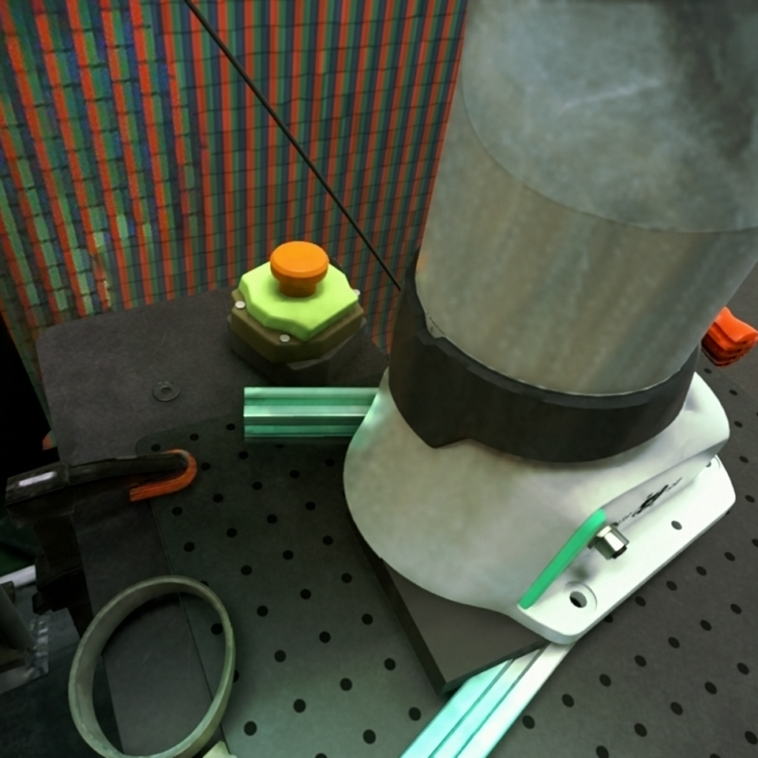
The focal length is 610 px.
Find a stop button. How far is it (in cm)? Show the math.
Location: (278, 319)
Opposite edges: (249, 272), (343, 366)
Size in pixels = √((343 − 249)² + (366 − 272)²) = 133 px
Actual size ≈ 10.1 cm
Distance = focal length × actual size ÷ size in pixels = 610 × 10.1 ÷ 133 = 46.3 cm
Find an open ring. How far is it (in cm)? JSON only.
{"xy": [204, 729], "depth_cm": 26.6}
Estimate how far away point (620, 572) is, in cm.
31.0
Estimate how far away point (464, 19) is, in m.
1.022
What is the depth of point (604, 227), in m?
0.167
